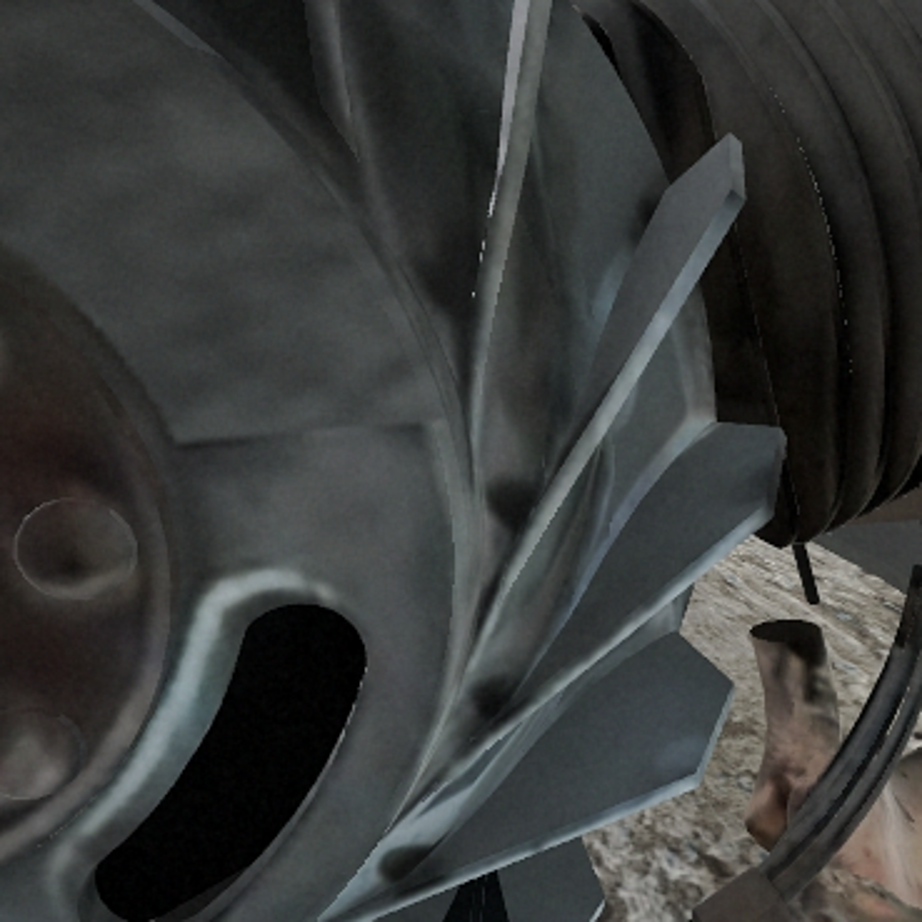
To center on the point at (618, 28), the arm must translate right.
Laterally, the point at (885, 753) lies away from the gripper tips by 9.0 centimeters right.
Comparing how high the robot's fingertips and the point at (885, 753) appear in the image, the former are lower.
